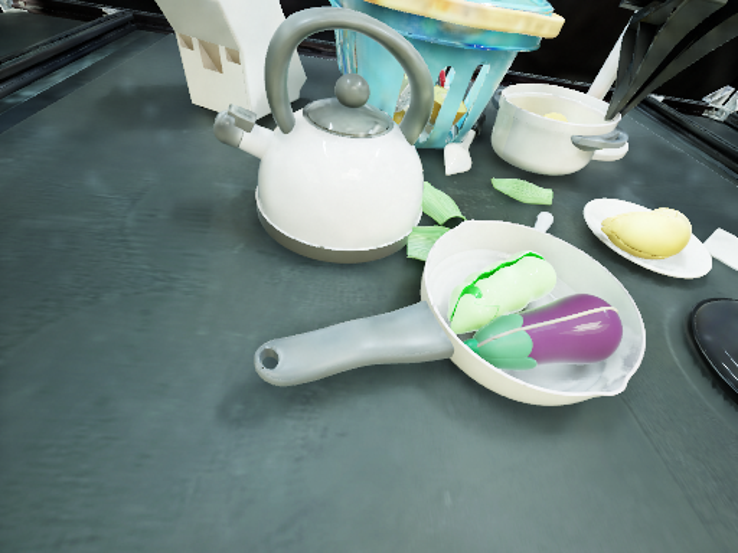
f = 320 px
If you measured straight from the white toy pot located at 559,147 to point 52,481 with a ruler, what would you get? Answer: About 407 millimetres.
Of the white toy pot located at 559,147 and the toy pea pod located at 528,271, which sits deeper in the scene? Answer: The white toy pot.
camera to the toy eggplant located at 539,342 distance pls Answer: About 155 millimetres.
I'm trying to figure out how much farther back the white toy kettle located at 359,198 is than point 108,526. Any idea? Answer: About 75 millimetres.
What distance is the kettle lid located at 353,121 from the camera at? Answer: About 188 millimetres.
Is point 561,9 in excess of 980 millimetres from the lens? Write 1 for yes and 0 for no. Answer: 0
Which sits further from the lens, point 52,481 or point 234,219? Answer: Point 234,219.
For the log: distance between point 108,526 and the white toy kettle located at 359,198? Answer: About 175 millimetres.
